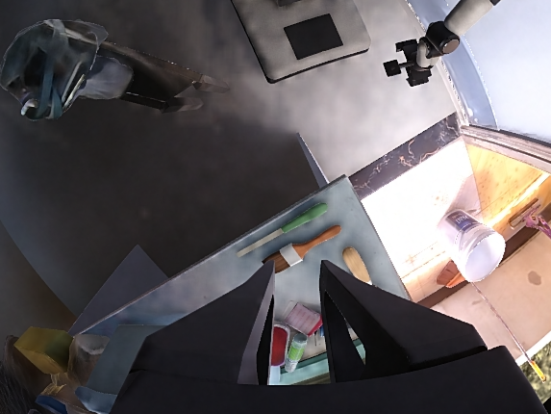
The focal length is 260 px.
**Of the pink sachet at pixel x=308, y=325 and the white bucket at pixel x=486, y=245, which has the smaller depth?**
Looks like the pink sachet.

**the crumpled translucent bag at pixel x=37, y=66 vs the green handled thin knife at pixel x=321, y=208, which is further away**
Looks like the crumpled translucent bag.

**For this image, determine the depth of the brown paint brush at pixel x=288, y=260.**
Its depth is about 0.412 m.

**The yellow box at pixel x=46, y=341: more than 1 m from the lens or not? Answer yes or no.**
No

